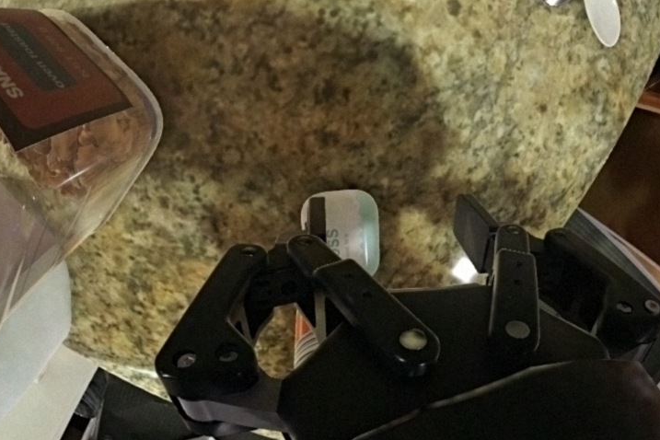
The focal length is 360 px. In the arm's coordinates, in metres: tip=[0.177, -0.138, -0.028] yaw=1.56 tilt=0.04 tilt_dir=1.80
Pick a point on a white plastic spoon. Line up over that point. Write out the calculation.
White plastic spoon: at (607, 4)
Going straight down, the gripper lands at: (375, 178)
Gap right in the image ≈ 0.164 m
Gap up in the image ≈ 0.123 m
Image right, in the arm's axes = (cos(yaw), sin(yaw)) = (cos(1.56), sin(1.56)) = (0.011, 1.000)
Image up, in the arm's axes = (-sin(yaw), cos(yaw)) = (-1.000, 0.011)
Move = gap right × image right + gap up × image up = 0.164 × (0.011, 1.000) + 0.123 × (-1.000, 0.011) = (-0.121, 0.165) m
Goal = tip + move = (0.177, -0.138) + (-0.121, 0.165) = (0.056, 0.027) m
Length of the move = √((-0.121)² + 0.165²) = 0.205 m
Lined up before the move (within 0.02 m)? 0.205 ≥ 0.02, so no
